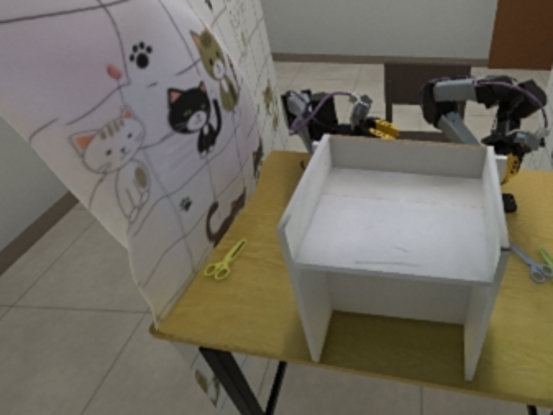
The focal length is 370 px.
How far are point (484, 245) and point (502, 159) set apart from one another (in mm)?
185

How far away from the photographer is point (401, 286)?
0.728 m

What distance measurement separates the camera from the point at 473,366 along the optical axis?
645mm

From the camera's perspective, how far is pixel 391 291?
0.749m

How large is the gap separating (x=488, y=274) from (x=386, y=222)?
183 millimetres

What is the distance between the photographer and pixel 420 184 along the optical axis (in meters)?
0.645

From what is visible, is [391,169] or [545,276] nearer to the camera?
[391,169]

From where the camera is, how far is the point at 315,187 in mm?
648

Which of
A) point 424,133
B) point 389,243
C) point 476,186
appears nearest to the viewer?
point 389,243

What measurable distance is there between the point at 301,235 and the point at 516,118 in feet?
1.827

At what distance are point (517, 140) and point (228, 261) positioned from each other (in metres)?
0.760

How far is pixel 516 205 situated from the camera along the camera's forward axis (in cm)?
92.4

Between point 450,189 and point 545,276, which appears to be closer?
point 450,189

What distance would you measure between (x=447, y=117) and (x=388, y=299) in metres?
0.545

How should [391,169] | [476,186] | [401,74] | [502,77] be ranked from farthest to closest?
[401,74] → [502,77] → [391,169] → [476,186]

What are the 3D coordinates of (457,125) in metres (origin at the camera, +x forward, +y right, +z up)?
(0.940, 0.504, 0.227)

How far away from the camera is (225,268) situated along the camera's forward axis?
1028 millimetres

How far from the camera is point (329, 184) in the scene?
27.47 inches

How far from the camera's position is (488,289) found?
50.0cm

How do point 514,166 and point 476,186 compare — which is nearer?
point 476,186

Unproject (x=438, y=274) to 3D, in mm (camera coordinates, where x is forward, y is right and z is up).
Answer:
(505, 231, -102)

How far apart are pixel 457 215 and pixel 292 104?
670mm

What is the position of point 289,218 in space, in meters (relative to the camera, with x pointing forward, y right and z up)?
(0.553, 0.023, -0.017)
